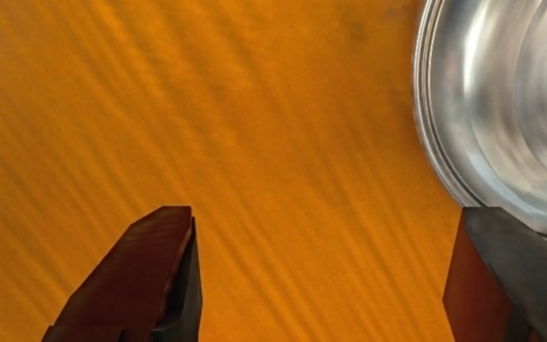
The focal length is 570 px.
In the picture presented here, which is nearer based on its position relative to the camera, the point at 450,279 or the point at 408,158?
the point at 450,279

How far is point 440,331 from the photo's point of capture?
0.19 metres

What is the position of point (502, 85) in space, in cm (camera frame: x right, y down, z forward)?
(4.7, -1.8, 11.7)

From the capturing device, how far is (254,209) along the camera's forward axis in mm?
169

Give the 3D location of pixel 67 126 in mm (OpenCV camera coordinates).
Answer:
(-57, -12, 157)

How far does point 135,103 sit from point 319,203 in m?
0.06

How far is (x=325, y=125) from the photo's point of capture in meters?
0.16

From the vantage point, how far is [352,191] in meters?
0.17

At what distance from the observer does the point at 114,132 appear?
0.520 ft

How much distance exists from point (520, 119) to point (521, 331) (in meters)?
0.05

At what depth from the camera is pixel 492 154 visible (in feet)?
0.41

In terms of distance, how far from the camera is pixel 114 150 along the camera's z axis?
16.0cm

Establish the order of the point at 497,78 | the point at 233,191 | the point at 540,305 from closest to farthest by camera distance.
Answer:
the point at 540,305 → the point at 497,78 → the point at 233,191

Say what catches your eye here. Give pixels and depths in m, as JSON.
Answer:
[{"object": "metal pot", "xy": [416, 37], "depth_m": 0.118}]

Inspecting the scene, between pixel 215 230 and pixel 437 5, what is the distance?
9.1 cm

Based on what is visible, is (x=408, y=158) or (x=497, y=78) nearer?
(x=497, y=78)

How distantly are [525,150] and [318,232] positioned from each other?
6.8 cm

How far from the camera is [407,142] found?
16.1 cm
